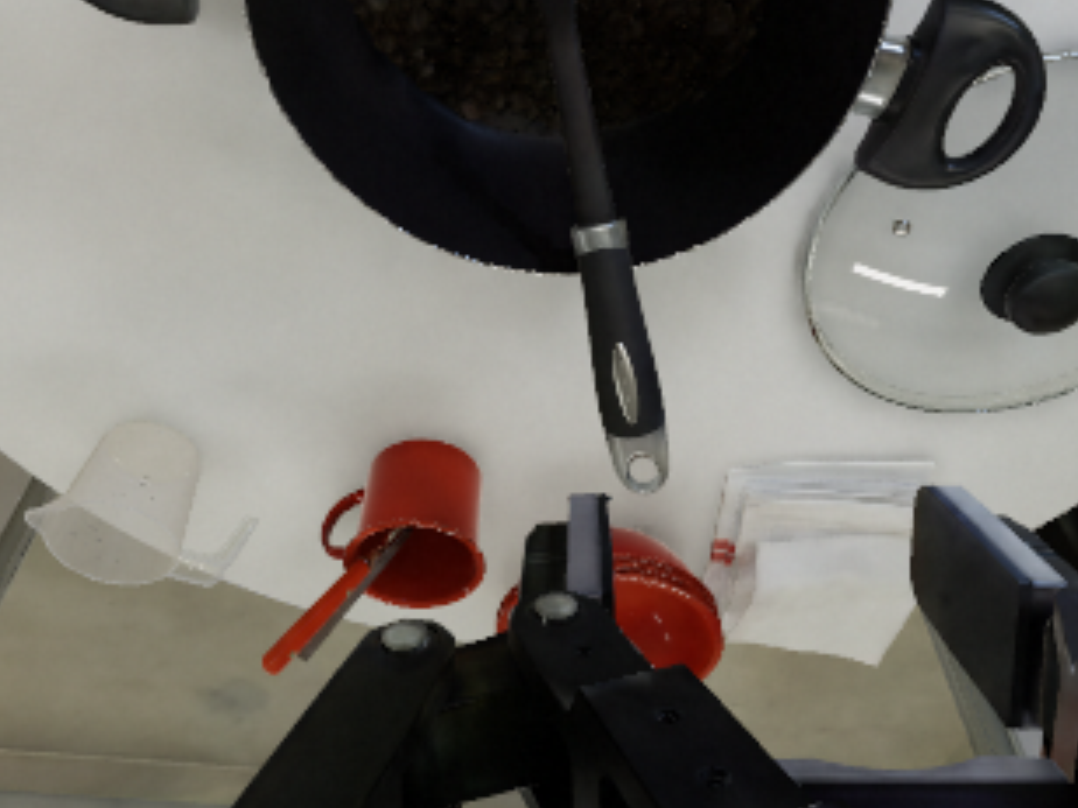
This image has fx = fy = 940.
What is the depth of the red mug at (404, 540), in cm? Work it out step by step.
Real size ≈ 11.2 cm
Edge pixels: (404, 441), (404, 608)
Apparent size = 608 − 441 = 167 px
Depth = focal length × real size / apparent size = 940 × 11.2 / 167 = 63.0 cm
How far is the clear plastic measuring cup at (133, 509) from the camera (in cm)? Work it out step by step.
Real size ≈ 11.3 cm
Edge pixels: (87, 462), (208, 587)
Apparent size = √((208 − 87)² + (587 − 462)²) = 174 px
Depth = focal length × real size / apparent size = 940 × 11.3 / 174 = 61.0 cm
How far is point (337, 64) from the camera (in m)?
0.441
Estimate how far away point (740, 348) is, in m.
0.596
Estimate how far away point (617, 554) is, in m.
0.639
